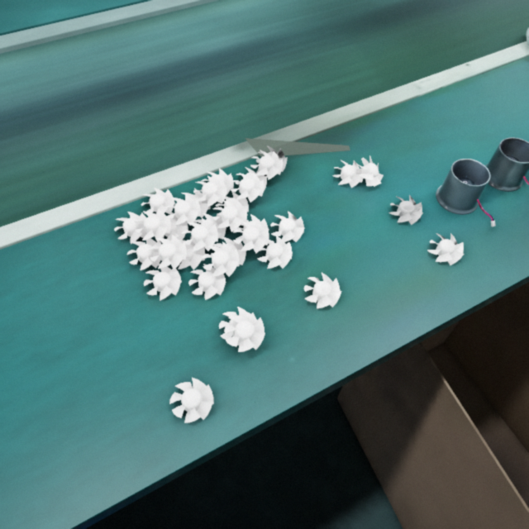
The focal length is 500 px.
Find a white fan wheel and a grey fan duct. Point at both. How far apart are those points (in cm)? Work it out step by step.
White fan wheel: at (205, 235), depth ~ 61.7 cm
Grey fan duct: at (470, 174), depth ~ 70.1 cm
Gap in the image plane ~ 37.5 cm
Depth gap = 70.1 - 61.7 = 8.4 cm
Distance = sqrt(gap in the image plane**2 + depth gap**2) = sqrt(37.5**2 + 8.4**2) = 38.4 cm
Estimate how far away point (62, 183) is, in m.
0.71
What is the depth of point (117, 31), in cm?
92.9
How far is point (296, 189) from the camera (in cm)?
71.0
